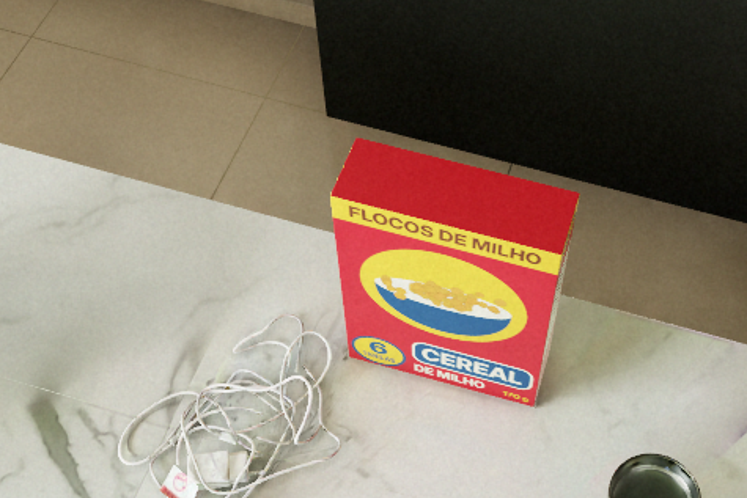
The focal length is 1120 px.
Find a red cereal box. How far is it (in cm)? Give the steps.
Position in the image: (401, 236)
Edge pixels: (336, 245), (559, 300)
Apparent span = sqrt((559 - 336)^2 + (300 - 245)^2) = 230 px
Physical span: about 22.0 cm
Distance = focal length * physical span / apparent span = 1120 * 22.0 / 230 = 107.1 cm
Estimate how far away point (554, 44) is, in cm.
222.6
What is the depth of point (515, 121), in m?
2.45
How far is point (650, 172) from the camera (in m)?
2.46
